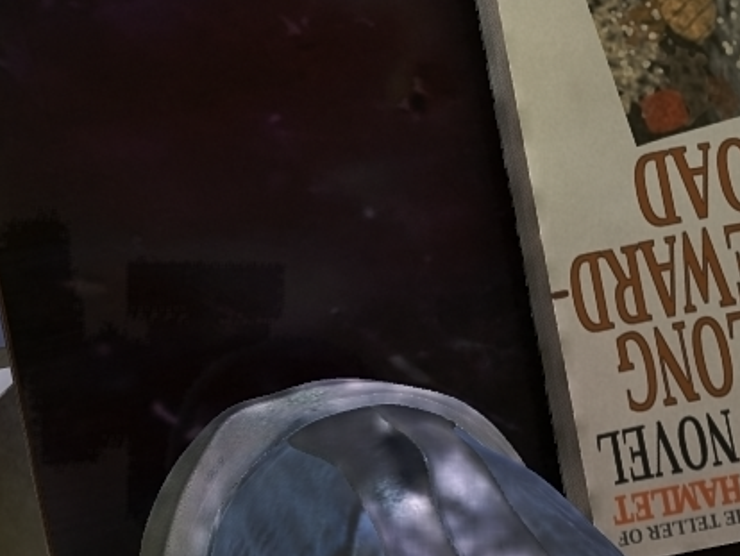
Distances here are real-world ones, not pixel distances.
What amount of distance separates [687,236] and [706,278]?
0.01m

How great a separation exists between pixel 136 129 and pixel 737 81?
0.17m

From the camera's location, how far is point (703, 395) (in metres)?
0.26

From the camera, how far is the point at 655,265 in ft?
0.84

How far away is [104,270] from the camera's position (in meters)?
0.24

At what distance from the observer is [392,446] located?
133 millimetres

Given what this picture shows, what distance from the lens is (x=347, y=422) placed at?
14.9cm

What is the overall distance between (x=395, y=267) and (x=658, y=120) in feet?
0.28

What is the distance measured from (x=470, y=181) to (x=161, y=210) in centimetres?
9.2

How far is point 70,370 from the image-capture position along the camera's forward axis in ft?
0.79

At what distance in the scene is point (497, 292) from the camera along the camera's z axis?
0.27 metres

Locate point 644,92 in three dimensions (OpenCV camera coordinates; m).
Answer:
(0.077, -0.053, 0.255)

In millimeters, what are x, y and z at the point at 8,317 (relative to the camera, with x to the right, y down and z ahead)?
(-102, 11, 239)

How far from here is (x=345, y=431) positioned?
0.14 meters

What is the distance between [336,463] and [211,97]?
147 mm

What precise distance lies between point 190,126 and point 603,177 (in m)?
0.12

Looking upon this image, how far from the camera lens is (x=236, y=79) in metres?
0.25

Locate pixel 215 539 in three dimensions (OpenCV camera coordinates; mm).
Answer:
(-28, 46, 157)
